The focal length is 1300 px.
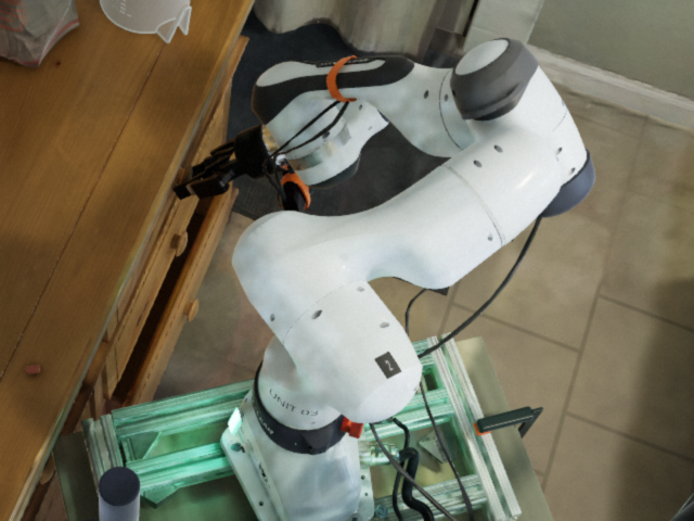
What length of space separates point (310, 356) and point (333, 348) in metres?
0.029

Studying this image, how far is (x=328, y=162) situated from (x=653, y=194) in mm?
1375

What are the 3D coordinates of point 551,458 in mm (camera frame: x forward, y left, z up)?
(2595, -408, -395)

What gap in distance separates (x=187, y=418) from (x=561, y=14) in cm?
156.8

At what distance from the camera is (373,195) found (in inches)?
110.99

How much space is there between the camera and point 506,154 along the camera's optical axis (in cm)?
136.1

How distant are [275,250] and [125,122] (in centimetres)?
53.5

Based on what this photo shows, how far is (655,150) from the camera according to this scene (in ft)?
9.819

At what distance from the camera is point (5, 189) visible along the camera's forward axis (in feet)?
5.647

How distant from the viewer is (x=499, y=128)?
1.403 m

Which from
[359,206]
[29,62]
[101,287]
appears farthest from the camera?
[359,206]

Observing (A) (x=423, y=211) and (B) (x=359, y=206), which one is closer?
(A) (x=423, y=211)

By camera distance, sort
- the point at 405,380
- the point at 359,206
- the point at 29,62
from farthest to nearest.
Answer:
1. the point at 359,206
2. the point at 29,62
3. the point at 405,380

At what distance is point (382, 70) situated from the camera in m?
1.631

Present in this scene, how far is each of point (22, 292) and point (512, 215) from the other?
2.175ft

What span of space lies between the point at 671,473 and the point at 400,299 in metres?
0.652

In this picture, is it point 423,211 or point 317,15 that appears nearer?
point 423,211

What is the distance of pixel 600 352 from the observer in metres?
2.724

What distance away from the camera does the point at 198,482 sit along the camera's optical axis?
1664mm

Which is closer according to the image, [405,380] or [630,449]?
[405,380]

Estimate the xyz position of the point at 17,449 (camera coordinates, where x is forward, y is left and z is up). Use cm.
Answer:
(155.8, 39.5, -22.7)

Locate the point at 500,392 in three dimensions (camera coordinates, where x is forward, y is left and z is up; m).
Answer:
(1.797, -0.212, -0.182)

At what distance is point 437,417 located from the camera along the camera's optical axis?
5.660 feet
